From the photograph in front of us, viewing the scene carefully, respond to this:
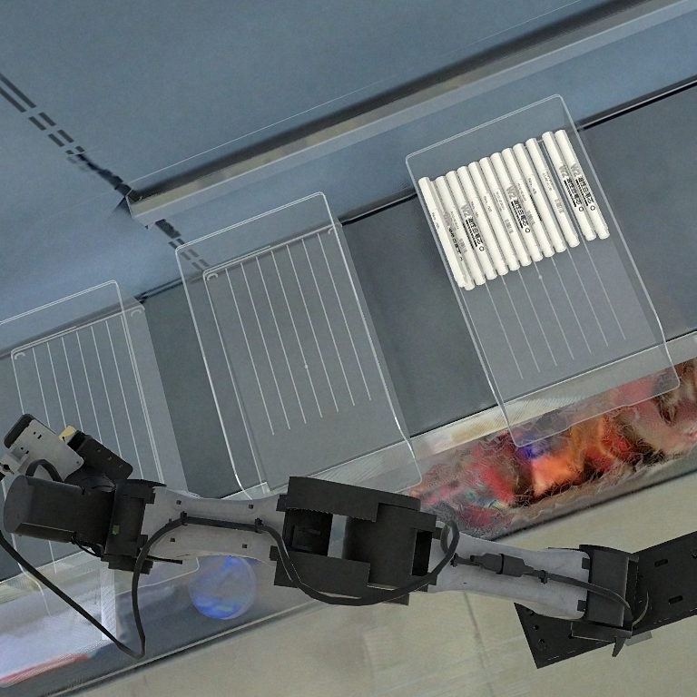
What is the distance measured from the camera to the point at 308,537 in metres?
1.082

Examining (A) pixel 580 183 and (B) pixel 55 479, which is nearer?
(B) pixel 55 479

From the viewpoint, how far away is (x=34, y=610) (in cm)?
197.9

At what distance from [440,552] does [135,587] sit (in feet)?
0.940

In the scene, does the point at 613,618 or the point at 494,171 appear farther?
the point at 494,171

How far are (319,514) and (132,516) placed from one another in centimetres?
20.3

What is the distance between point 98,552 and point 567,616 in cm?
45.6

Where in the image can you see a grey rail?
(219, 187)

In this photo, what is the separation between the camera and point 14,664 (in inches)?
77.34

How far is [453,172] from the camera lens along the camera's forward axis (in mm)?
1492

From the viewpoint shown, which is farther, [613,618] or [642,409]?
[642,409]

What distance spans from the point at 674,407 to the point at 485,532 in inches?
13.18

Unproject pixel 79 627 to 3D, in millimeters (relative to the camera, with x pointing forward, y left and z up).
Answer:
(1955, 409, -424)

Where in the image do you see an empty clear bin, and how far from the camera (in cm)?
(305, 354), 149.2 cm

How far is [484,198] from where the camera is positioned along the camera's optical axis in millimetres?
1476

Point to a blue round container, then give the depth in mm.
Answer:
[229,594], 1939 mm

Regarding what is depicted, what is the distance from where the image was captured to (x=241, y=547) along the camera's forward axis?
1089 mm

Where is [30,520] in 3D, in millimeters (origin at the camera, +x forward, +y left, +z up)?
(1193, 295, -160)

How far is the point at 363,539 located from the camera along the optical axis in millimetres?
1078

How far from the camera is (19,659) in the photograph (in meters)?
1.965
